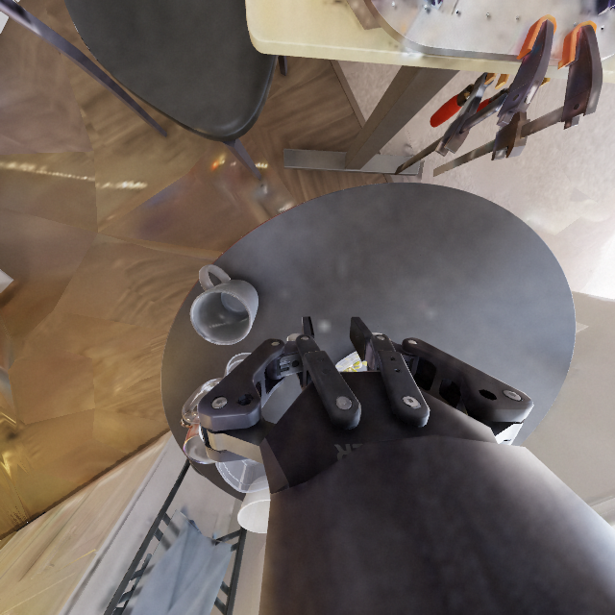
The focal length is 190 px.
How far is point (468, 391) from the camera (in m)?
0.085
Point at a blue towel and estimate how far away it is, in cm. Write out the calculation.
Pixel: (186, 580)
Endpoints: (145, 560), (218, 593)
Size in pixels = sqrt((218 - 145)**2 + (593 - 560)**2) = 80 px
Physical size ~ 33.1 cm
Distance from the camera = focal length * physical size / size in pixels = 190 * 33.1 / 80 = 78.6 cm
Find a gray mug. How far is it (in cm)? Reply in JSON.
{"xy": [229, 301], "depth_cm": 38.3}
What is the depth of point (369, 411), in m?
0.075
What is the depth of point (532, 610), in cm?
2.1
